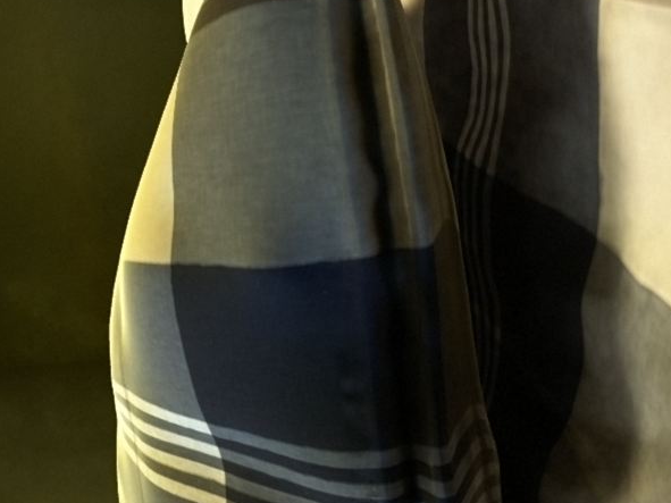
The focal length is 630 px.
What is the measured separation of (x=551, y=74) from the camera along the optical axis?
0.181m

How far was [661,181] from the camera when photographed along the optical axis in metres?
0.139

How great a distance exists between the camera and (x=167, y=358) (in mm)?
211

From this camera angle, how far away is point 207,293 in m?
0.190

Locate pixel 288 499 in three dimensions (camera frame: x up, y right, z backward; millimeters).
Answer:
(-81, -15, -195)

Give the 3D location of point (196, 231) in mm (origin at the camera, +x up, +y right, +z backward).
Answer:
(6, -43, -190)

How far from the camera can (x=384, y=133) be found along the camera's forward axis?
6.51 inches

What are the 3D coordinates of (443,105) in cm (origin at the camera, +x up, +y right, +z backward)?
(6.9, 5.1, -28.7)

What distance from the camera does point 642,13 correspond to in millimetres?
129

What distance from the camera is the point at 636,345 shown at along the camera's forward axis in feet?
0.524

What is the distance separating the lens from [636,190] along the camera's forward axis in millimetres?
151

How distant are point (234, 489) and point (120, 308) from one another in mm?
99

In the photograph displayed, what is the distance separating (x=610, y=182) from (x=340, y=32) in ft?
0.279

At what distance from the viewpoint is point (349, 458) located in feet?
0.586

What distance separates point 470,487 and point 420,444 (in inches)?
0.96

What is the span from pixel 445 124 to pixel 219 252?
0.141 metres

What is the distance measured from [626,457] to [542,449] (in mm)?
57
